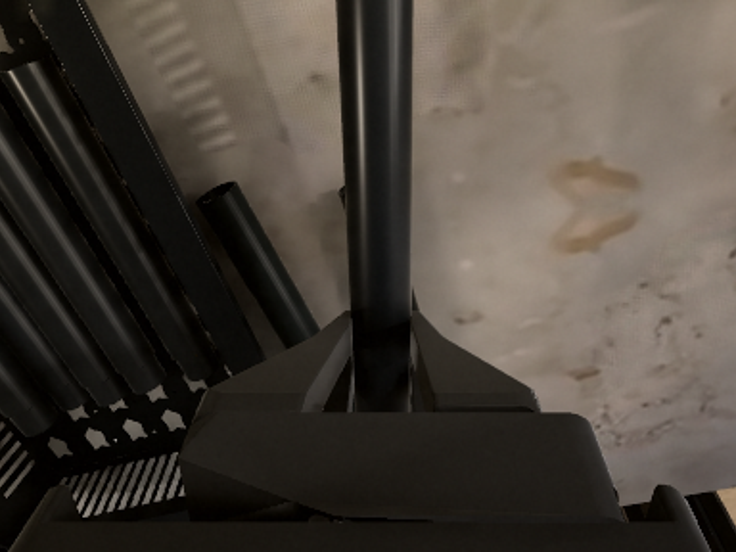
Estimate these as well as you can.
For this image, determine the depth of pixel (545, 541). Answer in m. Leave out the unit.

0.085

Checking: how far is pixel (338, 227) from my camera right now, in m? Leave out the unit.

0.254

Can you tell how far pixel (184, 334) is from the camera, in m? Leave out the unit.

0.262

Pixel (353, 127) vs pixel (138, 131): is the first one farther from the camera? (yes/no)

no

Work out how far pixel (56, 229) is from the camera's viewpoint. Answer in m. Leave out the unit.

0.241

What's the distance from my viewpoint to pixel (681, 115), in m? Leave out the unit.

0.224

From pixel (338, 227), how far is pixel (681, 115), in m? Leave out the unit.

0.138

